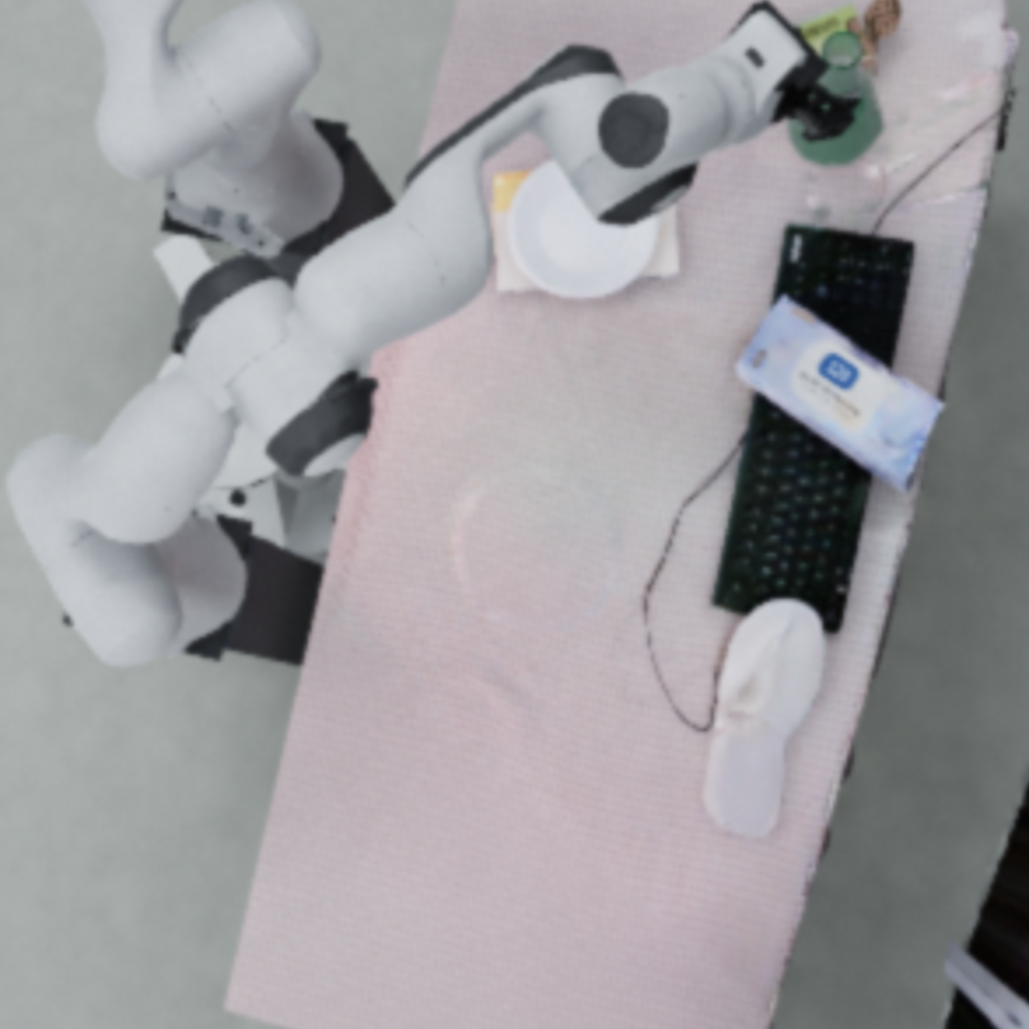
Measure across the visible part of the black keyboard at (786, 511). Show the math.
True size ≈ 14.1 cm
Edges: (732, 500), (860, 526)
Size in pixels = √((860 − 732)² + (526 − 500)²) = 131 px
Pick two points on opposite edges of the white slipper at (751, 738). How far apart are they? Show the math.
True size ≈ 26.1 cm
Edges: (724, 825), (796, 598)
Size in pixels = √((796 − 724)² + (825 − 598)²) = 238 px
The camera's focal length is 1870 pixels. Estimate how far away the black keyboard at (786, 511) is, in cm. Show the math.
Distance = focal length × true size / size in pixels = 1870 × 14.1 / 131 = 201.3 cm
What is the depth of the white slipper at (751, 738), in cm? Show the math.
Distance = focal length × true size / size in pixels = 1870 × 26.1 / 238 = 205.1 cm
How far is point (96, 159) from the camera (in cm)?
317.3
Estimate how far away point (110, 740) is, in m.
3.004
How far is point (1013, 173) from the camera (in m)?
2.810
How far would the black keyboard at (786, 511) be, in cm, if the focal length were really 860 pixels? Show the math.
Distance = focal length × true size / size in pixels = 860 × 14.1 / 131 = 92.6 cm
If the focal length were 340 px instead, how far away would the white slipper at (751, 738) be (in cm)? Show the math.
Distance = focal length × true size / size in pixels = 340 × 26.1 / 238 = 37.3 cm
